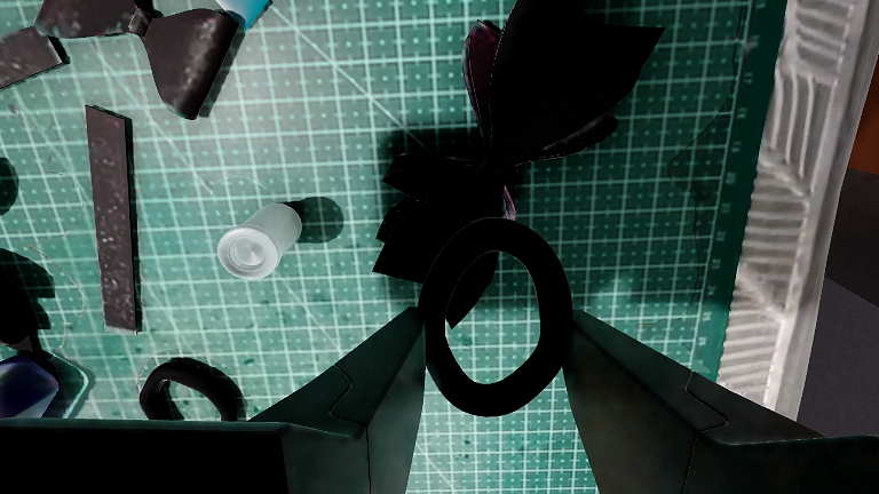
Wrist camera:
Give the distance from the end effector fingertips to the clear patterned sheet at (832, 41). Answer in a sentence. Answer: I estimate 13.6 cm.
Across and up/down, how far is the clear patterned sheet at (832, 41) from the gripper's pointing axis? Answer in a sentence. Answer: Shift 10.4 cm right and 6.3 cm up.
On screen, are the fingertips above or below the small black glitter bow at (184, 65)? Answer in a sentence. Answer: The fingertips appear below the small black glitter bow at (184, 65) in the image.
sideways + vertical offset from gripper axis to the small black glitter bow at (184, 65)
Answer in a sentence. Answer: Move 8.6 cm left and 5.7 cm up.
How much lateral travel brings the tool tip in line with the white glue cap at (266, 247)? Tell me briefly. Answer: About 6.0 cm left, I think.
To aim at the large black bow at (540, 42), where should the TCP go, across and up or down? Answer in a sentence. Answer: That's 1.4 cm right and 6.2 cm up.
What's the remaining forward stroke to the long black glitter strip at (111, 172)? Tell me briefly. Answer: Something like 5.6 cm.
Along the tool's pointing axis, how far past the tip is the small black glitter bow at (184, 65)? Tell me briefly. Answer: Estimated 5.1 cm.
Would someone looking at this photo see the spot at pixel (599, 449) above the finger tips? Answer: No.
